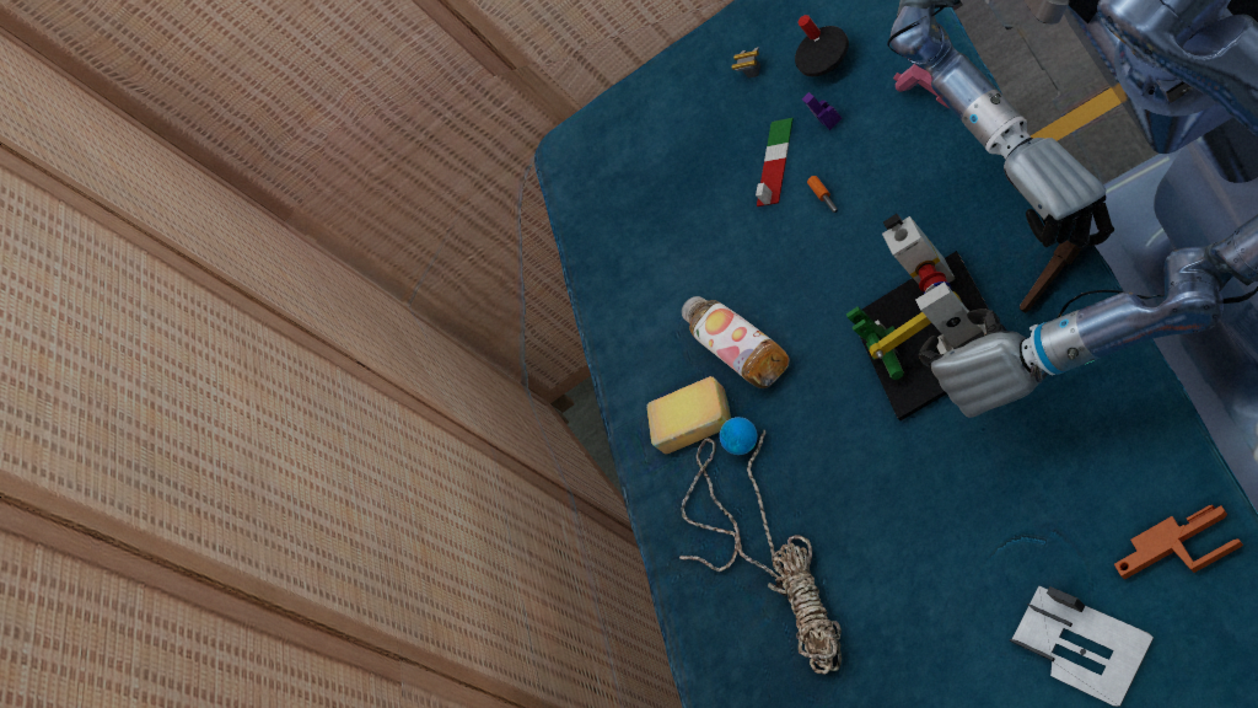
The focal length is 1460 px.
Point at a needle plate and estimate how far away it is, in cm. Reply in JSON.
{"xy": [1041, 616], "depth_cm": 159.4}
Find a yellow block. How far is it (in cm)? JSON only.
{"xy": [697, 414], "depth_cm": 195.7}
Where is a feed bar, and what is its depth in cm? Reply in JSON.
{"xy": [1149, 541], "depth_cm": 155.4}
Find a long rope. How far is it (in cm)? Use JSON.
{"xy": [741, 552], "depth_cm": 183.7}
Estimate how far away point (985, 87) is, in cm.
173.5
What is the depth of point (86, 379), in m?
1.632
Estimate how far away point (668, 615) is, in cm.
187.7
